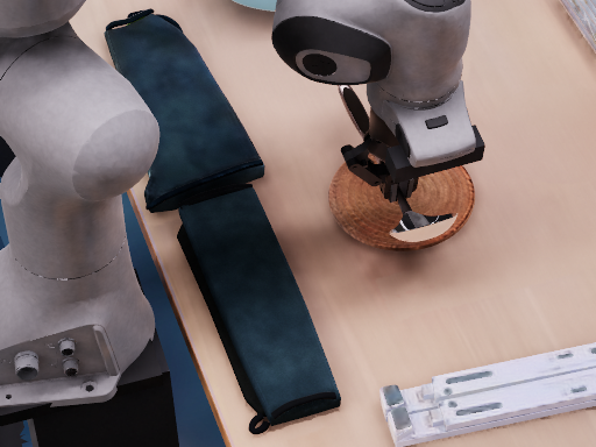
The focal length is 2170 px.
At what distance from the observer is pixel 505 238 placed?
223.1 cm

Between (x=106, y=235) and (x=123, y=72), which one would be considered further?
(x=123, y=72)

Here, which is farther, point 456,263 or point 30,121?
point 456,263

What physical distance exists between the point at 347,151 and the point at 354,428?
0.274m

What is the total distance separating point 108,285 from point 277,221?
0.881ft

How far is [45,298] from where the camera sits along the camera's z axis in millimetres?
2037

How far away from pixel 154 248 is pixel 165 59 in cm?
25.7

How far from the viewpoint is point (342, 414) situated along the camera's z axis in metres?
2.088

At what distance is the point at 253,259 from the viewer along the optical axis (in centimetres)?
219.1

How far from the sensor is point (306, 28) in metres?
1.952

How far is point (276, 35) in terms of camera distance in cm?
197.8

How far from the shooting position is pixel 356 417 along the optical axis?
2.085 m

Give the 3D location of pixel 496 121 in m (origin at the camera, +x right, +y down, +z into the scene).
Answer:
(0.214, -0.110, 2.343)

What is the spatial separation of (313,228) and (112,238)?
0.991 ft

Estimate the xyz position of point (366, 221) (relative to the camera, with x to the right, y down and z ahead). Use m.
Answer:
(0.070, -0.002, 2.244)

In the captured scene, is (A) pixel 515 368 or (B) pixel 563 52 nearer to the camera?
(A) pixel 515 368

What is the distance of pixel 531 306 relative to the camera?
216.9 cm
